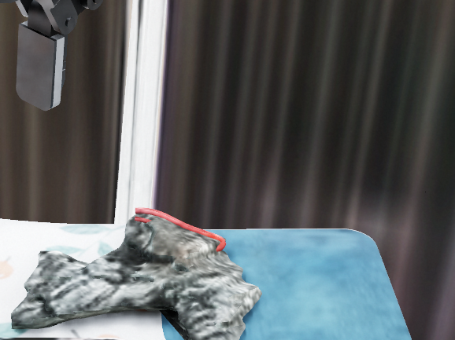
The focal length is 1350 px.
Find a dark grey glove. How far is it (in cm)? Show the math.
Location: (210, 292)
Endpoints: (38, 261), (259, 299)
Apparent size = √((259 − 38)² + (299 − 261)²) = 224 px
True size ≈ 14.3 cm
Depth = focal length × true size ÷ apparent size = 1350 × 14.3 ÷ 224 = 86.2 cm
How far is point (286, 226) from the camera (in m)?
1.197
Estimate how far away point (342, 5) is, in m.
1.075
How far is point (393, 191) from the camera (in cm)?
114.8
